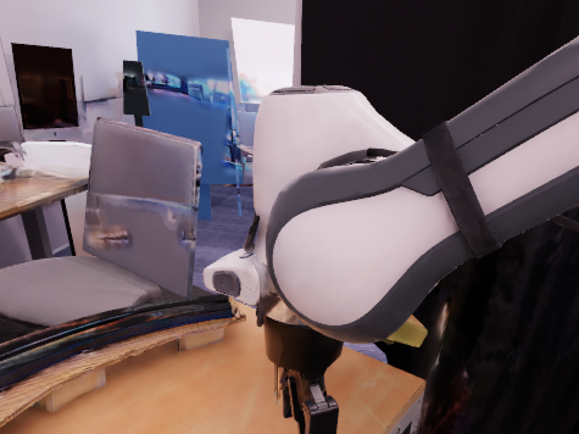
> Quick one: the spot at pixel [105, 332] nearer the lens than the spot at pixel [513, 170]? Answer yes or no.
No.
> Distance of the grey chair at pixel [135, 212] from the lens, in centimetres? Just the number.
189.7
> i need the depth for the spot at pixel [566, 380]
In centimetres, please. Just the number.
123.5
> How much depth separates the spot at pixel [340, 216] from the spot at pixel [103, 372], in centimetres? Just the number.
43.5
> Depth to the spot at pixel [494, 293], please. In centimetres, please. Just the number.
117.3
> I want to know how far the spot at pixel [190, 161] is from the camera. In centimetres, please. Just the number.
167.1
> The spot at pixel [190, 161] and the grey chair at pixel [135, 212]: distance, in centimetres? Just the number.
37.8
